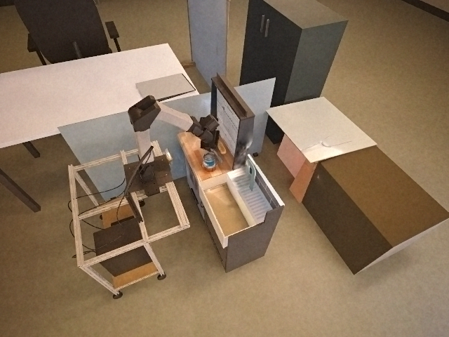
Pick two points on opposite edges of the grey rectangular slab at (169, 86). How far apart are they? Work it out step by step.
True size: about 30.4 cm
Edge pixels: (141, 93), (190, 82)
Size in the image = sqrt((190 - 141)^2 + (93 - 82)^2) = 50 px
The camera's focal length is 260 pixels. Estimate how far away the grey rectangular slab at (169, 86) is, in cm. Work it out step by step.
Distance from the camera = focal length * true size / size in the image = 260 * 30.4 / 50 = 158.1 cm
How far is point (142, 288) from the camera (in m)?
1.545
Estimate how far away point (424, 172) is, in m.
2.147
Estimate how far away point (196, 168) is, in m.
1.434
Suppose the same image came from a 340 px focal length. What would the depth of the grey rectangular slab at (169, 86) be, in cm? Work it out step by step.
Distance from the camera = focal length * true size / size in the image = 340 * 30.4 / 50 = 206.7 cm
